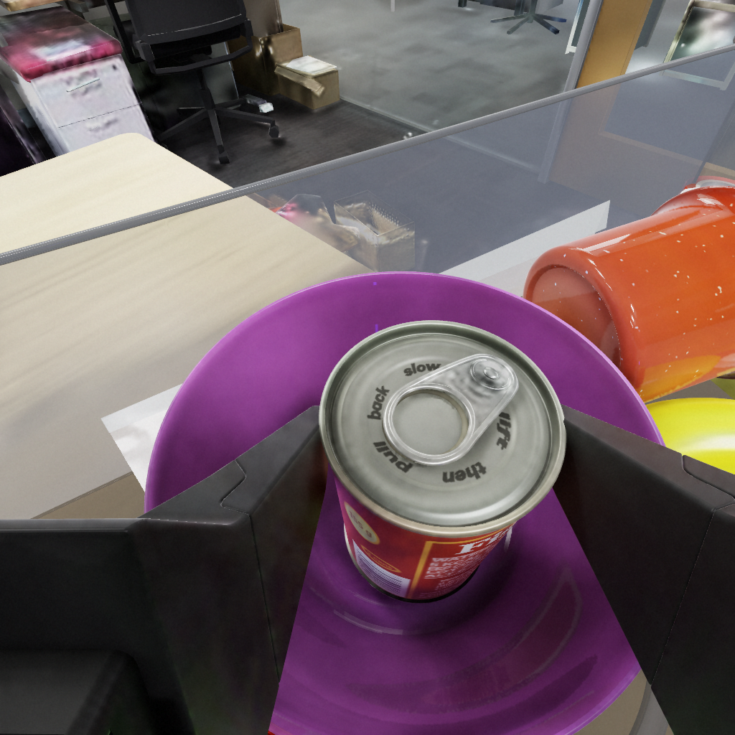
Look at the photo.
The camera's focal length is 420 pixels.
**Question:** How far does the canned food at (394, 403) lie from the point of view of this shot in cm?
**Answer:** 9.8

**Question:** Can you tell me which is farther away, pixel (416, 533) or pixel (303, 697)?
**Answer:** pixel (303, 697)

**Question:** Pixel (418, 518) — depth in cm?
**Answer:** 8.4

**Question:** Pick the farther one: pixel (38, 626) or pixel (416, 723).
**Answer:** pixel (416, 723)

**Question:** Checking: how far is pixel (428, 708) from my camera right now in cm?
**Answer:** 11.2

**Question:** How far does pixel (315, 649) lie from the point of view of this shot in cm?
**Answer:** 13.1

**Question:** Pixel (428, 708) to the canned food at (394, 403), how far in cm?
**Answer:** 8.4

